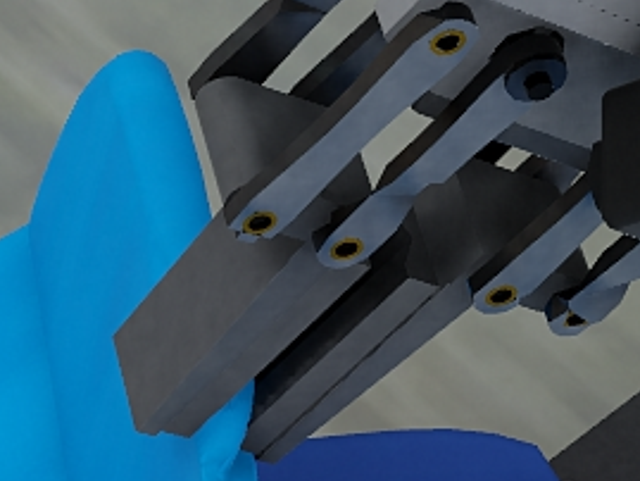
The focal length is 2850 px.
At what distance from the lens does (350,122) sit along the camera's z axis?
1.516 feet

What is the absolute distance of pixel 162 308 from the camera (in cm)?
52.7

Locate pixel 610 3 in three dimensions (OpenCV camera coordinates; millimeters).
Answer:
(46, -37, 448)

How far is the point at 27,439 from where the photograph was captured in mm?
650

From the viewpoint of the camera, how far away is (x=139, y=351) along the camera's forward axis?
53.1 cm

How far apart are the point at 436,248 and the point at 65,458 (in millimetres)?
153

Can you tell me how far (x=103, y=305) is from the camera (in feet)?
2.00

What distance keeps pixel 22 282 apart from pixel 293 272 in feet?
0.59

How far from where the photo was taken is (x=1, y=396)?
658 mm

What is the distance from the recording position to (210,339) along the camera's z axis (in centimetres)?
51.2

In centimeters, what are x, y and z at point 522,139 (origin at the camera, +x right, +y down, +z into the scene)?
(3.4, -1.7, 48.5)

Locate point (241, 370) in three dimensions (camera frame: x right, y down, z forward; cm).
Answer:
(-1.4, 2.4, 52.1)

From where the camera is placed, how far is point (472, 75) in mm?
467

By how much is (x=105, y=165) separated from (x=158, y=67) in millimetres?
24

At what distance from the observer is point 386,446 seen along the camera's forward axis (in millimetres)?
790

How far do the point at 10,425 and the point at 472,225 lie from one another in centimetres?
17.8

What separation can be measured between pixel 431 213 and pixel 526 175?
0.02 metres
